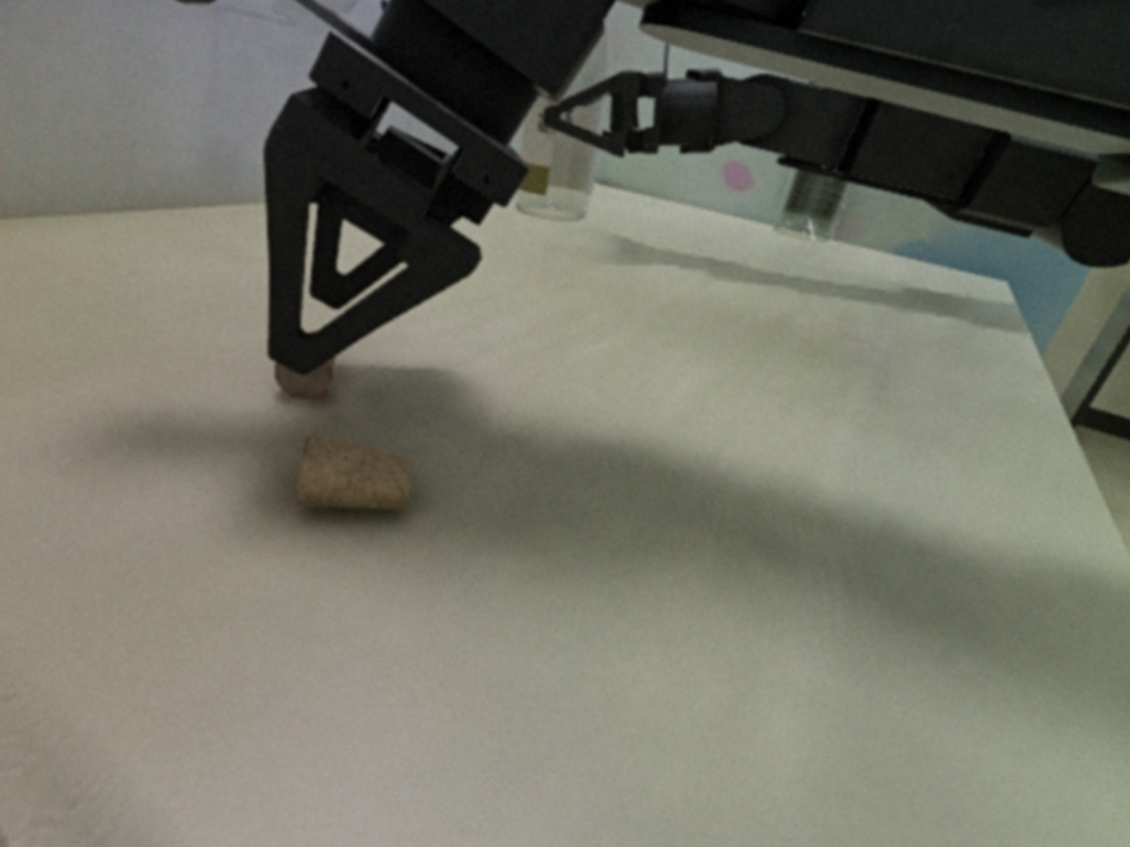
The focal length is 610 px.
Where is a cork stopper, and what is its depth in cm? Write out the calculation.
Position in the image: (365, 481)
Edge pixels: (298, 468), (410, 484)
Span in pixels = sqrt((410 - 298)^2 + (484 - 468)^2) = 113 px
Real span: about 3.3 cm
Distance from the camera = focal length * real span / span in pixels = 610 * 3.3 / 113 = 17.8 cm
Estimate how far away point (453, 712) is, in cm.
13.7
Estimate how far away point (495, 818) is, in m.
0.12
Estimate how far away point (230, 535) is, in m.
0.18
